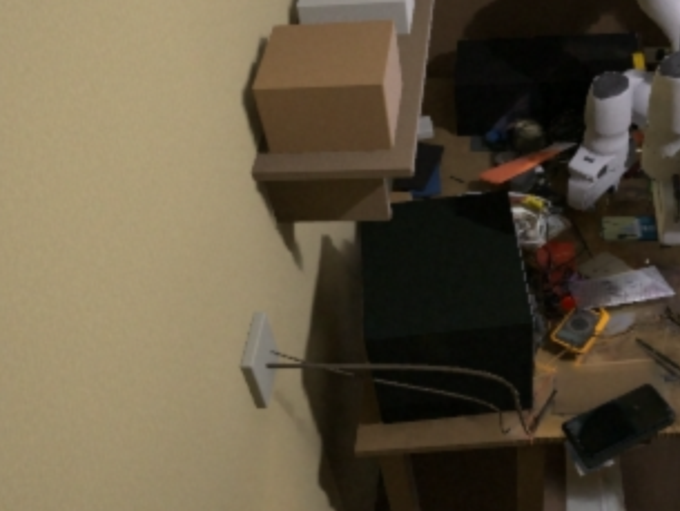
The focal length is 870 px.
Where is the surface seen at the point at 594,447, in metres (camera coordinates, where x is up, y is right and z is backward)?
(-0.320, 0.424, -1.403)

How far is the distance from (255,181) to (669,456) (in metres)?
1.464

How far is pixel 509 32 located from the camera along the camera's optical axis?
2.139 m

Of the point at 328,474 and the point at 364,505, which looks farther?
the point at 364,505

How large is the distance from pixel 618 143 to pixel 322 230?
0.602 meters

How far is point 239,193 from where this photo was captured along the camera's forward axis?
3.934ft

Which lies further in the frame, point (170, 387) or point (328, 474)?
point (328, 474)

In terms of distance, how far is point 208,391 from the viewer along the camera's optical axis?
3.491ft

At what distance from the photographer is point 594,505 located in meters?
2.092

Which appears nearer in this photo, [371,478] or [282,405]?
[282,405]

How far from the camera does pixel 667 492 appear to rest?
2.096 metres

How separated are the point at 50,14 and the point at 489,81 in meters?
1.364

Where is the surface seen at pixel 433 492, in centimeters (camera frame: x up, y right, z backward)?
(-61.4, 24.3, -220.9)

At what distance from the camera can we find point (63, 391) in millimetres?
737

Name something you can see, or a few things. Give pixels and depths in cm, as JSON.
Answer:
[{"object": "yellow multimeter", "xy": [578, 326], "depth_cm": 156.0}, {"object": "dark grey flat slab", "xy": [583, 460], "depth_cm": 140.0}]

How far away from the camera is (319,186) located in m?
1.305

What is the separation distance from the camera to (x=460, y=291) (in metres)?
1.397

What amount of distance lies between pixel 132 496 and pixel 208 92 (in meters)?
0.497
